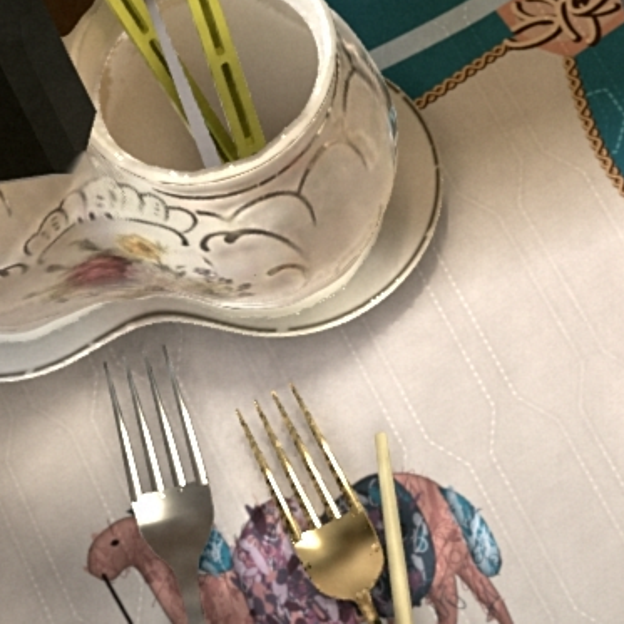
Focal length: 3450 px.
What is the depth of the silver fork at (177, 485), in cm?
112.1
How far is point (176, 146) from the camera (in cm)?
117.0
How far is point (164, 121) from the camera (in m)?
1.163
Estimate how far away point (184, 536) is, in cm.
112.5
